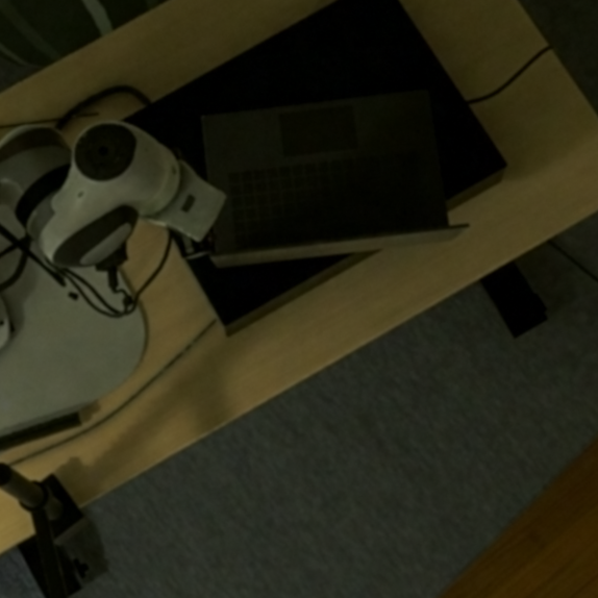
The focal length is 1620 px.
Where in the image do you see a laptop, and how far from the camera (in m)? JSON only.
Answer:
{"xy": [387, 190], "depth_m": 2.366}

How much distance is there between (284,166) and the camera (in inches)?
93.56

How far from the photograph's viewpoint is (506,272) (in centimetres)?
327.0

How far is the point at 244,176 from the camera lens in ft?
7.786

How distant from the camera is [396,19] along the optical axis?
96.06 inches

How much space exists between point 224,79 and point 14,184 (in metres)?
0.682

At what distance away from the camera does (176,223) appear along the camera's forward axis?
1.868m

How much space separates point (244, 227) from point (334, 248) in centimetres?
18.9

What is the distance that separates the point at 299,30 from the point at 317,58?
53mm

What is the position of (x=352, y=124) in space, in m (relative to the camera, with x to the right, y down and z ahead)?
(0.080, -0.257, 2.388)

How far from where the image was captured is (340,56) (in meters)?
2.428

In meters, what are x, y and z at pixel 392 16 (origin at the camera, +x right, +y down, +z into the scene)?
(0.142, -0.427, 2.441)

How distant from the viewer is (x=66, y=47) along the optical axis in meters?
3.304

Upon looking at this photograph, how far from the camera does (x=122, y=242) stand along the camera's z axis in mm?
1829
